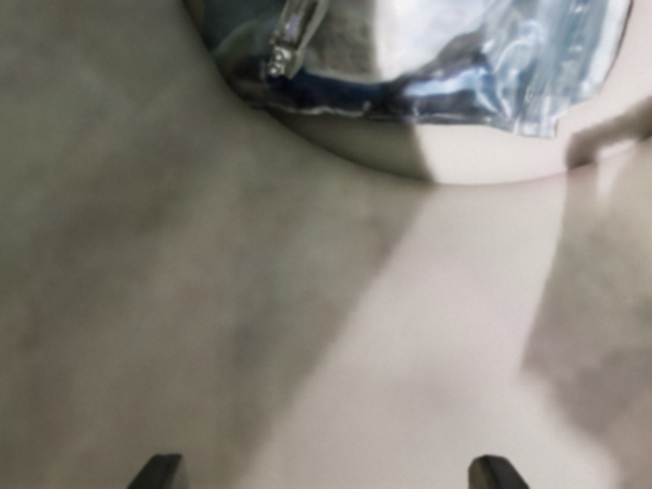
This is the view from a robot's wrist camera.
### hey which is further back, the spot at pixel (613, 309) or the spot at pixel (643, 133)
Reply in plain English.
Depth comparison of the spot at pixel (613, 309) and the spot at pixel (643, 133): the farther is the spot at pixel (643, 133).

### Please tell me the depth of the spot at pixel (196, 156) as seen from the camera. Reply in plain English.
The range from the camera to the spot at pixel (196, 156) is 24.1 centimetres.

### Tell me if the spot at pixel (55, 101) is nearer to the camera than 36 centimetres.
Yep

### How far is the spot at pixel (131, 48) away from the spot at pixel (78, 57)? Reply in plain English.
Measured point to point, the spot at pixel (131, 48) and the spot at pixel (78, 57) are 3.0 centimetres apart.

